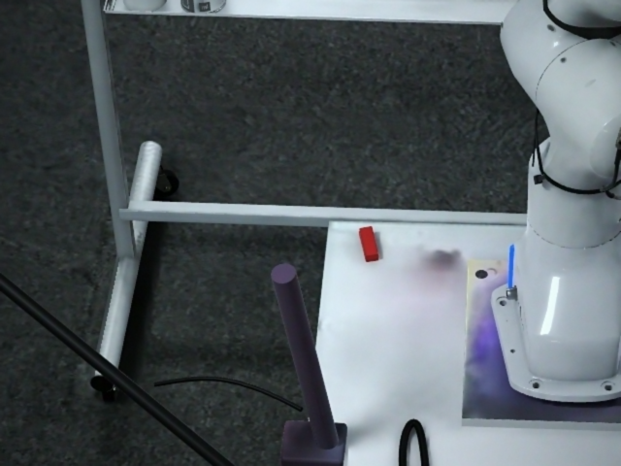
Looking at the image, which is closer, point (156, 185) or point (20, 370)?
point (20, 370)

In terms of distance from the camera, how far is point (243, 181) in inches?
156.92

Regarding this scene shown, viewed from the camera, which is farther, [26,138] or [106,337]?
[26,138]

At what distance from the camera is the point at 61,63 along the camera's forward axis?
4.238 meters

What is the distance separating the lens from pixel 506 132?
405.1 cm

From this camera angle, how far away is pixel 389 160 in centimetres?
400.9

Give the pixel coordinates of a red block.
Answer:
(370, 249)

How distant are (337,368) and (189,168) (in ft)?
4.690

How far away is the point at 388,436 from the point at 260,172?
4.902ft

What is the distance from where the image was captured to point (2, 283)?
2.157 meters

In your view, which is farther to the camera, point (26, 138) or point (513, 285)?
point (26, 138)

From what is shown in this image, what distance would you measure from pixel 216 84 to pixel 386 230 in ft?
4.699

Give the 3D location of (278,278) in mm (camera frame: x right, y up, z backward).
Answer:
(-32, -45, -2303)

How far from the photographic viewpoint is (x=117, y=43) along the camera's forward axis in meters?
4.275

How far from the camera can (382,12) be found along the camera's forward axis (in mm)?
3246

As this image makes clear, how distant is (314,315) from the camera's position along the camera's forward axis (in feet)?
12.283

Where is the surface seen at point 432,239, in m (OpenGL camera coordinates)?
(0.148, -0.008, -2.780)

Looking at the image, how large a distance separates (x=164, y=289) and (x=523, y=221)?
2.054ft
